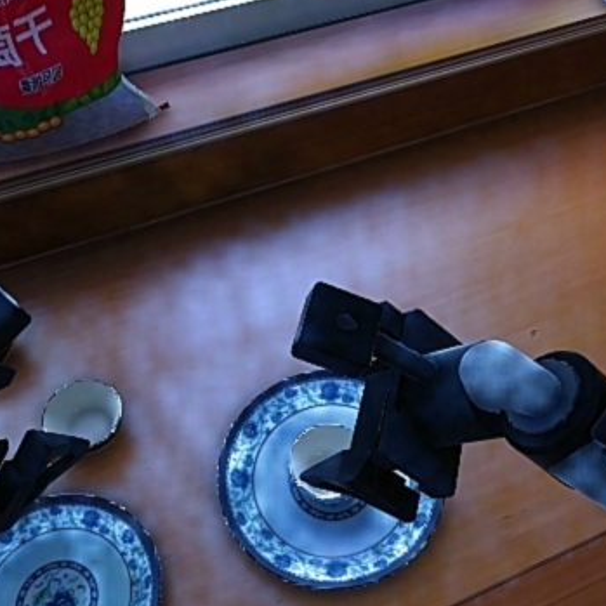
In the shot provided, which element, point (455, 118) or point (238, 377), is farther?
point (455, 118)

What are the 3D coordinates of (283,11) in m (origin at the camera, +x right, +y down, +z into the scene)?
(-0.019, -0.284, 0.781)

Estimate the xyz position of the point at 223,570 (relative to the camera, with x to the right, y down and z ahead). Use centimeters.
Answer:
(-5.9, 19.9, 61.4)

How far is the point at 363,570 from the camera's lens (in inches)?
23.56

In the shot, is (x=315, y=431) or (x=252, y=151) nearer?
(x=315, y=431)

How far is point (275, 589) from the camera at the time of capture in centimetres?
60.6

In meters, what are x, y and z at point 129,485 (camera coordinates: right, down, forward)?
(-0.136, 0.143, 0.651)

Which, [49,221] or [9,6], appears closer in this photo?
[9,6]

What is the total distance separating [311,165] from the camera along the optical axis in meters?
0.818

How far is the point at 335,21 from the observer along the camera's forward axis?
2.662 ft

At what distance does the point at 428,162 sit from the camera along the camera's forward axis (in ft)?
2.745

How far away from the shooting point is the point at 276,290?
750 millimetres

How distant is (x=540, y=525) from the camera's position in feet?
2.058

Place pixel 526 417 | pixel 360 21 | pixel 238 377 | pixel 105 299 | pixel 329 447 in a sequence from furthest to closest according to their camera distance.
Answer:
pixel 360 21 → pixel 105 299 → pixel 238 377 → pixel 329 447 → pixel 526 417

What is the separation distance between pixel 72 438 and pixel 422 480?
0.241m

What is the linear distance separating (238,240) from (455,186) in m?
0.229

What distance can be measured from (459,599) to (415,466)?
0.187m

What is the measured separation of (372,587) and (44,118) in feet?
1.475

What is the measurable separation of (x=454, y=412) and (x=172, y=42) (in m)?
0.483

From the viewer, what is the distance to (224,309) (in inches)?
29.11

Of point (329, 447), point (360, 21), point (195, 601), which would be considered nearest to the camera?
point (195, 601)

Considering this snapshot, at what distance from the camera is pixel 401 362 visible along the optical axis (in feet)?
1.488

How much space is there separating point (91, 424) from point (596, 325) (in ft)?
1.477
